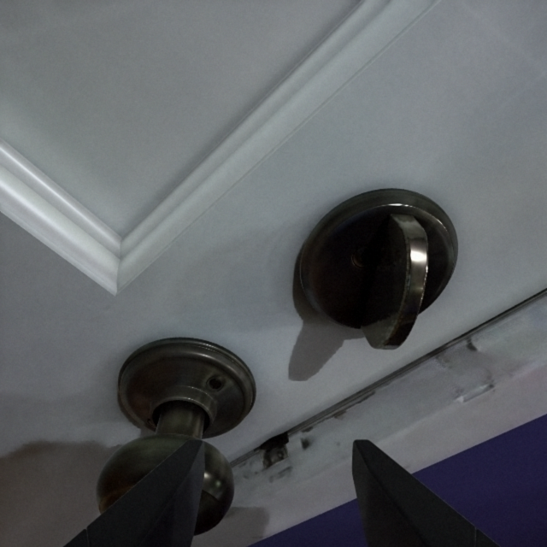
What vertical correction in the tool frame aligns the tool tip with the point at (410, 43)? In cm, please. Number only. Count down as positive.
-11.6

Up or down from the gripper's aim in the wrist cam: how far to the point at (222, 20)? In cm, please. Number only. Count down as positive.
-12.9

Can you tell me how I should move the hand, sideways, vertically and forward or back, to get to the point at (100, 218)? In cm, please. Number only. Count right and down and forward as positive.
(-7.6, -6.4, +6.5)

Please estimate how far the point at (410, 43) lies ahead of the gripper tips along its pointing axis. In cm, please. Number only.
2.9

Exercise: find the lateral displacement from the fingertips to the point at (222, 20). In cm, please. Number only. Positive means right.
-1.8

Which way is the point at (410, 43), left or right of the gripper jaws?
right

